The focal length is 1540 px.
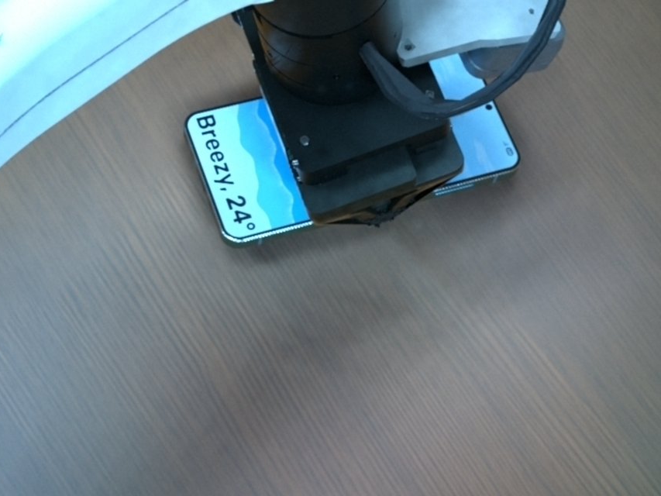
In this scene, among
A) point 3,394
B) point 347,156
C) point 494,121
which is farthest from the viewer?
point 494,121

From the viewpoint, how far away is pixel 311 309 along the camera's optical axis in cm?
69.5

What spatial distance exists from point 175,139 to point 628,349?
23.1 cm

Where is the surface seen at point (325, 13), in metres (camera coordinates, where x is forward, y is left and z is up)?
(0.547, 0.002, 0.084)

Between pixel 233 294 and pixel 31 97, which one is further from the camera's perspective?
pixel 233 294

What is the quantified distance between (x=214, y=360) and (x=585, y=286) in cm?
17.5

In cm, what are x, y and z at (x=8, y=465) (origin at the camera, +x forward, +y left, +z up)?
(65.6, 13.7, -9.3)

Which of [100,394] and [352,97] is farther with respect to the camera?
[100,394]

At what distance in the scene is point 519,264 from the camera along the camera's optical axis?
0.71 meters

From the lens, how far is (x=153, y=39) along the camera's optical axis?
0.41 m

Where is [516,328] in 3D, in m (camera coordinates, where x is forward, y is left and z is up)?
(0.701, -0.085, -0.037)

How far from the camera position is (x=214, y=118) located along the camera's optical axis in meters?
0.71

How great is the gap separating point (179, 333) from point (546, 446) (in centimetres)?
17.1

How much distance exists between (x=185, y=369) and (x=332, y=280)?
0.08 meters

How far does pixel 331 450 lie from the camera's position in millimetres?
672

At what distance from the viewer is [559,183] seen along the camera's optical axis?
729 millimetres

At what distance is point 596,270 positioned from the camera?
2.345ft

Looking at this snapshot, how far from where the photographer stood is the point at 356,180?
2.027 feet

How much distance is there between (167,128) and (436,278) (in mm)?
144

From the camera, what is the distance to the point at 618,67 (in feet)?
2.48

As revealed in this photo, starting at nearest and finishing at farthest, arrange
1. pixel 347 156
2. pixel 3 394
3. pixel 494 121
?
pixel 347 156, pixel 3 394, pixel 494 121

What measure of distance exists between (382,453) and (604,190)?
0.17 m

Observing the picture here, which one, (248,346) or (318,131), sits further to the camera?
(248,346)
